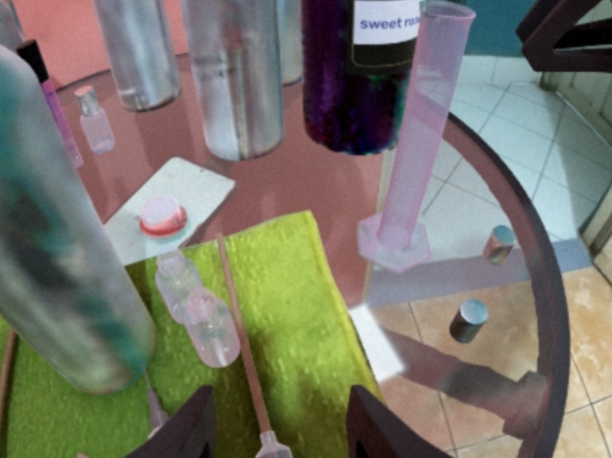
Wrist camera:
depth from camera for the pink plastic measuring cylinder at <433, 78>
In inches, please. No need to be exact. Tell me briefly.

Around 7 inches.

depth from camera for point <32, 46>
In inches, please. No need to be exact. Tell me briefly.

Around 10 inches.

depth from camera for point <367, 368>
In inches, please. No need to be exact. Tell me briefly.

Around 8 inches.

